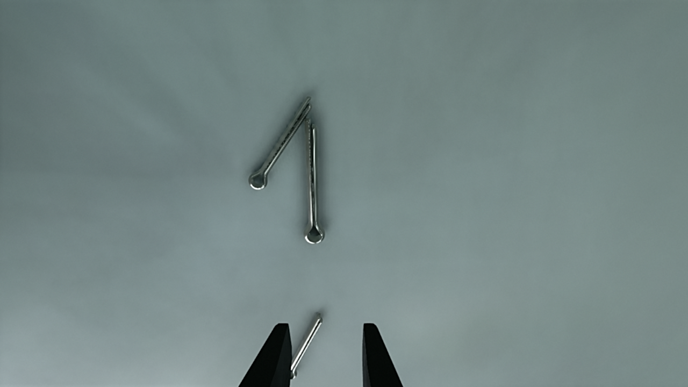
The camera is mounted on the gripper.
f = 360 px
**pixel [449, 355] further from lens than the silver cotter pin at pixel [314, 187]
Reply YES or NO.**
YES.

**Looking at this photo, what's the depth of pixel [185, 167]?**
13.0 cm.

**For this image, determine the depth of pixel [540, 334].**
18.1 cm.

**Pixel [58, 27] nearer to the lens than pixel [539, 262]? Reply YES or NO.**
YES.

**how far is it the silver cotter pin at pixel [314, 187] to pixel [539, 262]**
10.5 cm.

